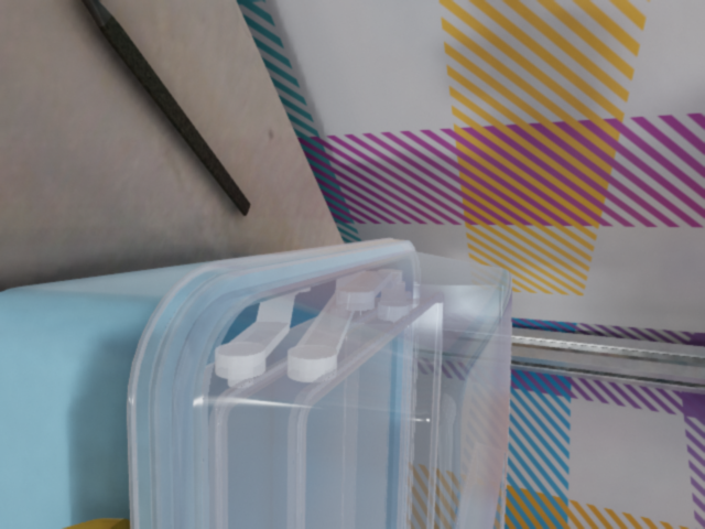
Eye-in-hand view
If we only count the gripper's forward direction, how far is the hand file from the fingertips? Use a full sentence.
Answer:
Only counting the approach direction, the hand file is forward of the fingertip plane by 0.107 metres.
If we only count the gripper's forward direction, how far is the spot at pixel (88, 9) from the fingertips? Use a full sentence.
Answer:
Only counting the approach direction, the spot at pixel (88, 9) is forward of the fingertip plane by 0.072 metres.
If we only count the gripper's forward direction, how far is the spot at pixel (611, 339) from the fingertips? Use a full sentence.
Answer:
Only counting the approach direction, the spot at pixel (611, 339) is forward of the fingertip plane by 0.305 metres.
If we only count the gripper's forward direction, how far is the spot at pixel (62, 31) from the fingertips? Use a full sentence.
Answer:
Only counting the approach direction, the spot at pixel (62, 31) is forward of the fingertip plane by 0.069 metres.
Relative to the gripper's current aim, how far over and up or down is the hand file? Use a full sentence.
Answer:
The alignment correction needed for the hand file in the gripper frame is 0.062 metres left and 0.074 metres up.
I need to center on the spot at pixel (62, 31). Shift left or right? Use a full sentence.
Answer:
To reach the spot at pixel (62, 31), the hand has to go left.
Determine the left-right offset of the spot at pixel (611, 339) from the fingertips. Use a full sentence.
Answer:
To line the gripper up with the spot at pixel (611, 339), it needs to move 0.220 metres right.
